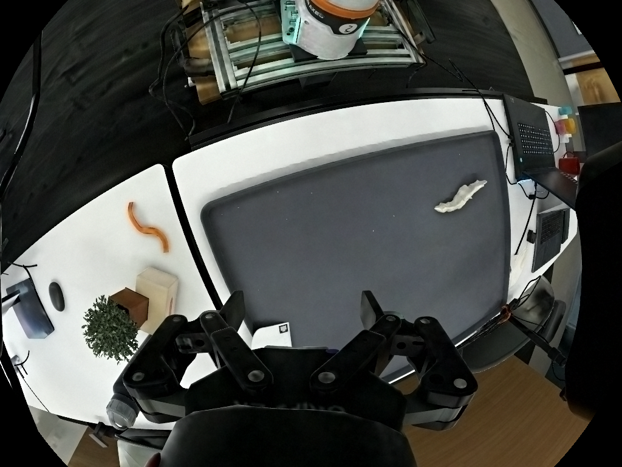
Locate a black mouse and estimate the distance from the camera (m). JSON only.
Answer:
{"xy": [54, 291], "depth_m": 0.346}

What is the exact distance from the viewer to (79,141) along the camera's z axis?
0.83 meters

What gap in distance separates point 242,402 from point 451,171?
604mm

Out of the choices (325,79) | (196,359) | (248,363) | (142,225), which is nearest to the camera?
(248,363)

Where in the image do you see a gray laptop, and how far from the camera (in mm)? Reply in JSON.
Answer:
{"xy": [549, 219], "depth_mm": 619}

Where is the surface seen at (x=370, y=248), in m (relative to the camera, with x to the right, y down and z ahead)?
(0.128, 0.032, 0.485)

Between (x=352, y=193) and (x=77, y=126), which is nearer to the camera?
(x=352, y=193)

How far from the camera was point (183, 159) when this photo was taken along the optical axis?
0.39m

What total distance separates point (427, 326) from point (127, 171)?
1397 millimetres

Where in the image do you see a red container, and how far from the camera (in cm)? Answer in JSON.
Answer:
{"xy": [562, 162], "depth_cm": 57.8}

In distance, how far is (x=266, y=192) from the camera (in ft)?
1.40

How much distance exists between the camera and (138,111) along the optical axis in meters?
0.89

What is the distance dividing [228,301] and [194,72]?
0.49 meters

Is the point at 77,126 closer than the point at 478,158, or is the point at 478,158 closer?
the point at 478,158

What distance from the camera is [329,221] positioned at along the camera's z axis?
0.46 m

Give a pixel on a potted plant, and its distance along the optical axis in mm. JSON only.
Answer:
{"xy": [127, 321], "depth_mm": 277}

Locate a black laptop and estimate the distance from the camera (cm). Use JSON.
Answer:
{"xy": [526, 149], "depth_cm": 51.3}

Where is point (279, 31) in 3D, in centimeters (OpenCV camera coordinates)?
(-7.4, -47.9, 40.3)

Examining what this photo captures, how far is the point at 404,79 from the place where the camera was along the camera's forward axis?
1113 mm

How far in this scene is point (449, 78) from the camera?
1157 millimetres

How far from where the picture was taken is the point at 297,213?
0.45 meters

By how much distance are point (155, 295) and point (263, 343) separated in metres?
0.25
